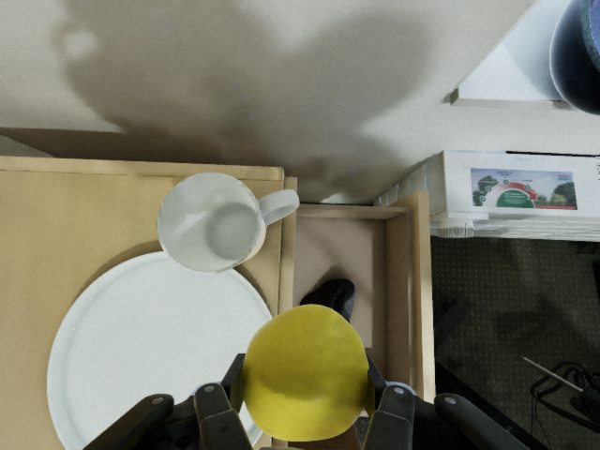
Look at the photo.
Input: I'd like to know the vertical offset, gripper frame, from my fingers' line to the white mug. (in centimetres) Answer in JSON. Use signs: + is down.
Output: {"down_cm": -11.3}
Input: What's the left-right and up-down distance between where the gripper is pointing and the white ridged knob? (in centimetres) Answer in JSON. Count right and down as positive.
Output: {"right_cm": 29.8, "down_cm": -11.0}
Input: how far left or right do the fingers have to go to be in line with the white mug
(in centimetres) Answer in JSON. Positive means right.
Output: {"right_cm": -11.7}
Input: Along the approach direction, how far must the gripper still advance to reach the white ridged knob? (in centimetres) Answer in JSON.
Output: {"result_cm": 30.1}
